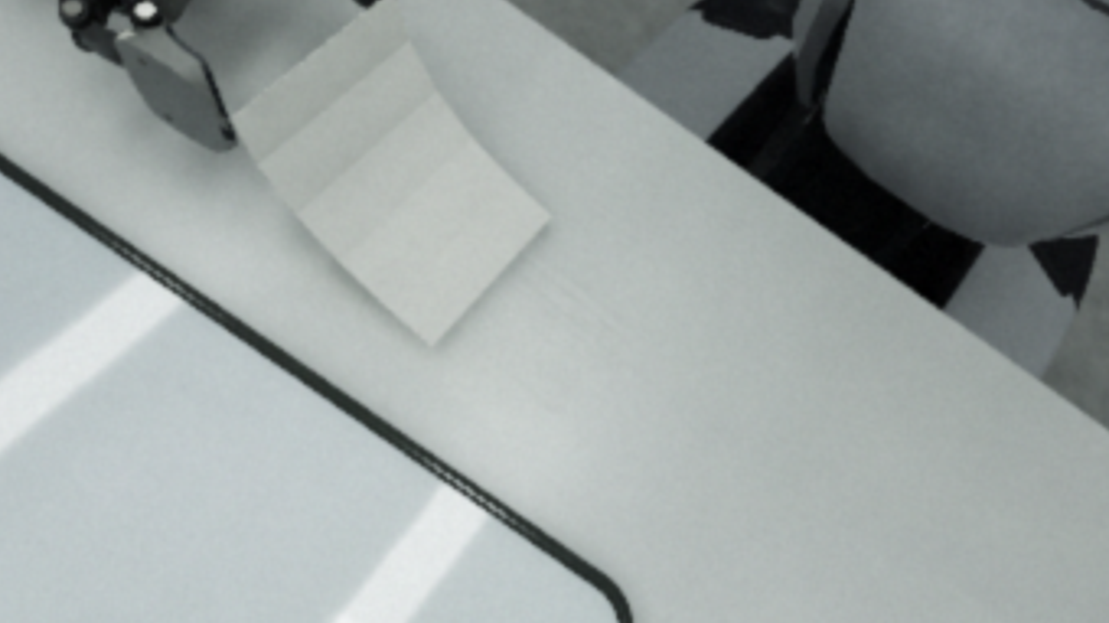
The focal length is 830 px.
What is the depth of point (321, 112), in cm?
36.4
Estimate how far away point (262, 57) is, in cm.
43.8
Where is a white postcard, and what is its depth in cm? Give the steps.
Location: (406, 210)
Edges: (306, 55), (489, 286)
Size in pixels = √((489 - 306)² + (286 - 55)²) = 295 px
Real size ≈ 13.2 cm
Distance from the camera = focal length · real size / size in pixels = 830 · 13.2 / 295 = 37.1 cm
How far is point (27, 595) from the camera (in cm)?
32.6
